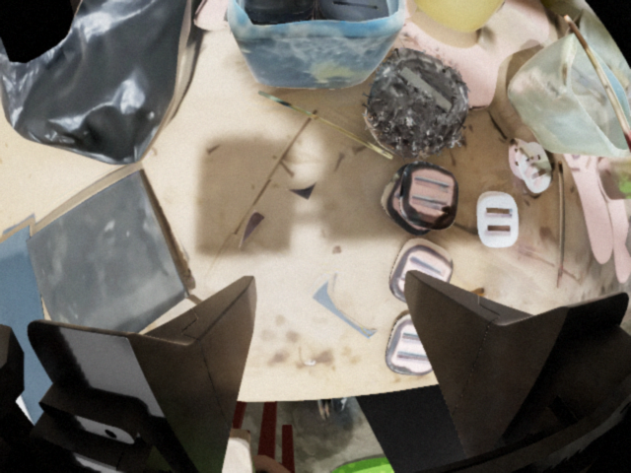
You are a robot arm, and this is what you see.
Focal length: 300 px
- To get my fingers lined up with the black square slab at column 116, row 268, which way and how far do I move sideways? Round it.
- 13 centimetres to the left, approximately.
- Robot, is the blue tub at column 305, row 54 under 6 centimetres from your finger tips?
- No
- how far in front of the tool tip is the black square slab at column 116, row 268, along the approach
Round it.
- Approx. 6 centimetres.
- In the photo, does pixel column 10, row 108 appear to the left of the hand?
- Yes
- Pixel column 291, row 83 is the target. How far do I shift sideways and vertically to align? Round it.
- I'd say 2 centimetres to the left and 9 centimetres up.
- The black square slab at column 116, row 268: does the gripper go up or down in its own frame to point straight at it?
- For pointing at the black square slab at column 116, row 268, the required vertical shift in the tool frame is down.
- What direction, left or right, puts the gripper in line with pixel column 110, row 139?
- Left.
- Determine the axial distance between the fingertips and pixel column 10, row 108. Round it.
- That'd be 8 centimetres.
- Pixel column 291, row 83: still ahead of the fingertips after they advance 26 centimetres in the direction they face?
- No
